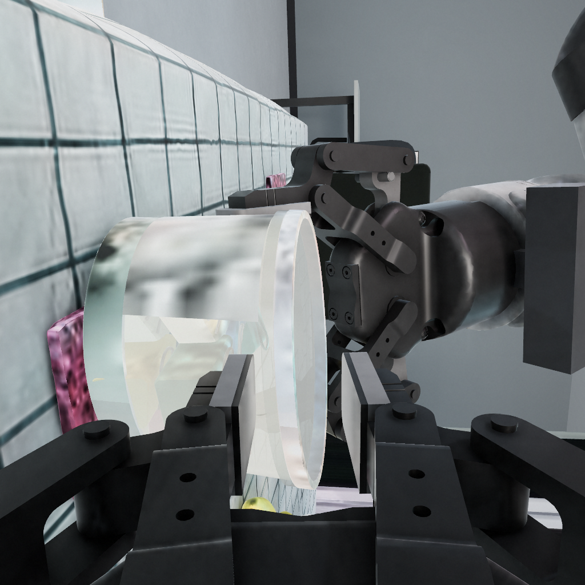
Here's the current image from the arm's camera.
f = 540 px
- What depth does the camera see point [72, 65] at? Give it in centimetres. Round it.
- About 18 cm.
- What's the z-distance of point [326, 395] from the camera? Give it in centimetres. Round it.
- About 24 cm.
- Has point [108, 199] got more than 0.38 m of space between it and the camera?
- No.
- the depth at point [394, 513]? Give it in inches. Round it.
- About 3 in.
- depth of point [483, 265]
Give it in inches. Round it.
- About 11 in.
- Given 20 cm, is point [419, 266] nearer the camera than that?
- No.
